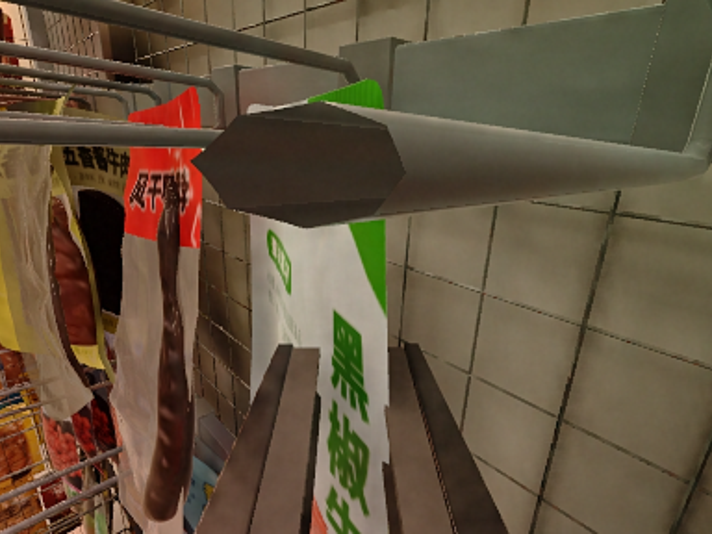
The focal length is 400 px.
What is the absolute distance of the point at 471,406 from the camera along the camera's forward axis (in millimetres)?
237

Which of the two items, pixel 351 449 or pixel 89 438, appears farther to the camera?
pixel 89 438

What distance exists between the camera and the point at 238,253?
0.410 m

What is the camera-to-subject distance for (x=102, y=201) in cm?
34.1

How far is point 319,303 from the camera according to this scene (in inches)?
4.76

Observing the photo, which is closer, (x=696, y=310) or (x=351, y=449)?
(x=351, y=449)

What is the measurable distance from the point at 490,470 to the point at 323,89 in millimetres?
227

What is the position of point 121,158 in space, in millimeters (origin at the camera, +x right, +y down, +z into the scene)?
(-200, -92, 333)

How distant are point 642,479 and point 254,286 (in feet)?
0.664

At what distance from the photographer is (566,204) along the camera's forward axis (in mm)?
175

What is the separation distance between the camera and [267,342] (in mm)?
217

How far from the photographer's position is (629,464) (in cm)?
18.2

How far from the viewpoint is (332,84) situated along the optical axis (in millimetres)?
167

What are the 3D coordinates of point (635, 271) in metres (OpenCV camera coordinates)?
(0.113, 0.002, 0.165)

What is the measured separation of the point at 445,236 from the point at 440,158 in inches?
8.34

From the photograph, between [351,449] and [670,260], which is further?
[670,260]
